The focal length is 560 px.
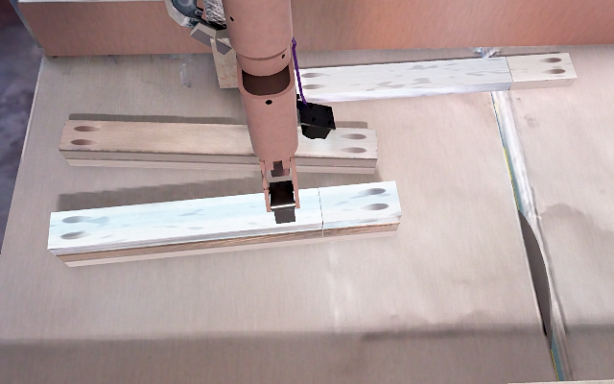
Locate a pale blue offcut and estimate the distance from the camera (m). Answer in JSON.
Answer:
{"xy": [342, 206], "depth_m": 0.626}

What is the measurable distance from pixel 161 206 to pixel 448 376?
36.6 cm

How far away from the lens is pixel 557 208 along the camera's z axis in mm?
696

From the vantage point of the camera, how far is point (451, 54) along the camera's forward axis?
79.9cm

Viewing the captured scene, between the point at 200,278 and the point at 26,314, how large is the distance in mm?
198

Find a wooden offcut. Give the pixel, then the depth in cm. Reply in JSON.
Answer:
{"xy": [386, 226], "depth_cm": 64.4}

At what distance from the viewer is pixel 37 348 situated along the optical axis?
0.614m

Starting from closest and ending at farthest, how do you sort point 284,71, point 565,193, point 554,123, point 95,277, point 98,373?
point 284,71
point 98,373
point 95,277
point 565,193
point 554,123

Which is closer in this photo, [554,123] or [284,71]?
[284,71]

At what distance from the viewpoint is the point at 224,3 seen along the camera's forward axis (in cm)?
38.2

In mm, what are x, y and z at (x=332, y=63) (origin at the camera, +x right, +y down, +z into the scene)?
(36, -181, 788)

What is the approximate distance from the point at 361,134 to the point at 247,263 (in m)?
0.210

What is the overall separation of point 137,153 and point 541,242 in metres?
0.502

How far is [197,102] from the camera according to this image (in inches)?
29.81

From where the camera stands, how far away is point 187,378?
1.977 ft

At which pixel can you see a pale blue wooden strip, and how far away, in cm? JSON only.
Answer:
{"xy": [133, 230], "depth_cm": 61.0}

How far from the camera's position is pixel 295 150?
18.91 inches

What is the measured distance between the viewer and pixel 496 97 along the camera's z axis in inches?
30.84

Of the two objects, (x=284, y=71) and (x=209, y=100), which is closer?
(x=284, y=71)

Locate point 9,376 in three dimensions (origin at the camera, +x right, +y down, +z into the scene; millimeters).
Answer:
(-321, 199, 601)
